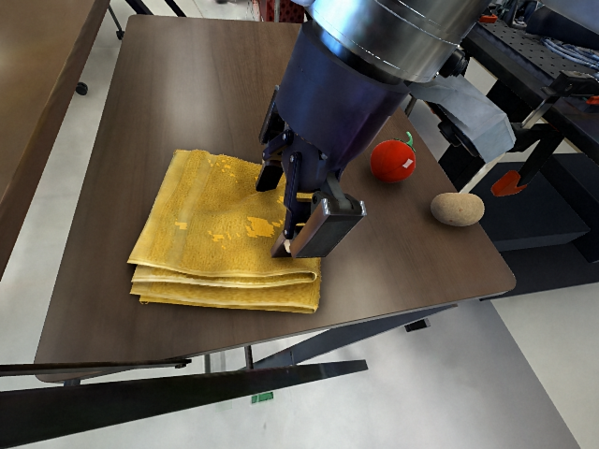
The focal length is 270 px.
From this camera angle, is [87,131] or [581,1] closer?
[581,1]

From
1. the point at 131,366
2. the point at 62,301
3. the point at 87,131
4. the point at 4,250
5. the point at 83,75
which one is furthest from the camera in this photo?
the point at 83,75

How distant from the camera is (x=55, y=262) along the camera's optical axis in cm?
93.9

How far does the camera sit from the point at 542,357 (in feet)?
3.155

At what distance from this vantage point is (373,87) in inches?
5.39

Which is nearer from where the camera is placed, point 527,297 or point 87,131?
point 527,297

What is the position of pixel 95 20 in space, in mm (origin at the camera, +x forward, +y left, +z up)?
(249, 189, 190)

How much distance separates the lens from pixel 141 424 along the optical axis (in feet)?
2.384

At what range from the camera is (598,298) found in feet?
3.707

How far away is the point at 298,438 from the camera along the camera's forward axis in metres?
0.751

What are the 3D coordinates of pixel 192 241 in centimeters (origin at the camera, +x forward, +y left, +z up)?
(25.2, 10.1, -1.6)

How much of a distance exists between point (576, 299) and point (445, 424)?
0.823 m

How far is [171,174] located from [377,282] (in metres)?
0.243

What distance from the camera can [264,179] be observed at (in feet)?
0.918

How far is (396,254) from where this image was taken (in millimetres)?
292

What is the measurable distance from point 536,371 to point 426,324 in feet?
1.451

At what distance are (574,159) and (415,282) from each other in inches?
53.27
